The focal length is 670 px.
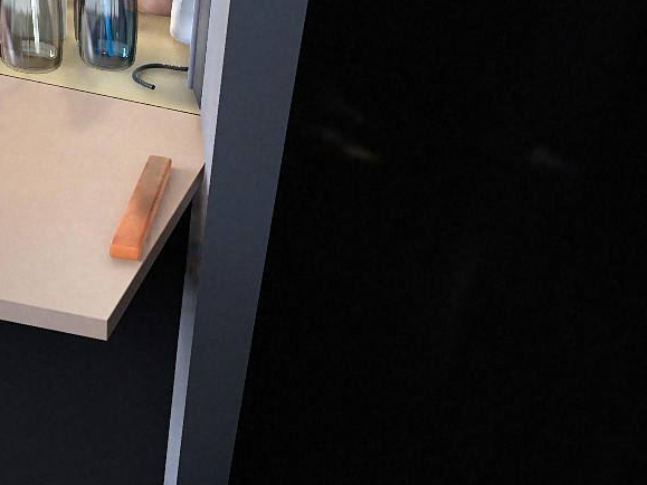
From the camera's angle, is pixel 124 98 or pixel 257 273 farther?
pixel 124 98

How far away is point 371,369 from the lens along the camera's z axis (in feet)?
3.318

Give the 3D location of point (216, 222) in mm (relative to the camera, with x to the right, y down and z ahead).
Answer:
(-102, -18, 633)

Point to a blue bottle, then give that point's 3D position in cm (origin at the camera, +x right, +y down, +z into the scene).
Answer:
(106,20), at (-26.1, -26.7, 80.6)

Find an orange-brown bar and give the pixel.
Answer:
[125, 244]

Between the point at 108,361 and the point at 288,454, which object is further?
the point at 288,454

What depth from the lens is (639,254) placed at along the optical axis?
0.875 m

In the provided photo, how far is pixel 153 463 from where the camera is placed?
42.48 inches

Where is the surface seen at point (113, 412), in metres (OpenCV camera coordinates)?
(-0.324, 0.263, 1.031)

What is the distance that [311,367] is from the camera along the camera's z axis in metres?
1.011

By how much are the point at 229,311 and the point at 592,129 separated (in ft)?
1.556

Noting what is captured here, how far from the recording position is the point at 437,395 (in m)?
1.017

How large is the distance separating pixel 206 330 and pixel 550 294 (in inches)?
19.19

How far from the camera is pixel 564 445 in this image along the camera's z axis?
1.044m

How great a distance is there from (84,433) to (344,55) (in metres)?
0.714

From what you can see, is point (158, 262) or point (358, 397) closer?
point (158, 262)

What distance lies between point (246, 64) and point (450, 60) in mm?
300

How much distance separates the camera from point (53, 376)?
1004 millimetres

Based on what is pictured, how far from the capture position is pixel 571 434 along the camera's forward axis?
3.382ft
